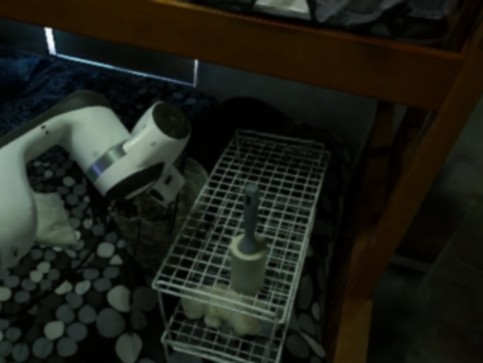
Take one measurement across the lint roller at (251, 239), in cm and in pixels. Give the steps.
True span ≈ 5.2 cm
Opposite edges: (233, 239), (263, 239)
Span in pixels = 263 − 233 = 30 px
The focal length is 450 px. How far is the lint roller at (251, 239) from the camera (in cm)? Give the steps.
Distance = focal length × true span / span in pixels = 450 × 5.2 / 30 = 78.0 cm
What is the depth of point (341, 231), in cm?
195.9
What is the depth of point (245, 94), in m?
2.041
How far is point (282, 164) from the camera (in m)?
1.570
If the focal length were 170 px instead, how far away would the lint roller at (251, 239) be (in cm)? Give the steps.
Distance = focal length × true span / span in pixels = 170 × 5.2 / 30 = 29.5 cm
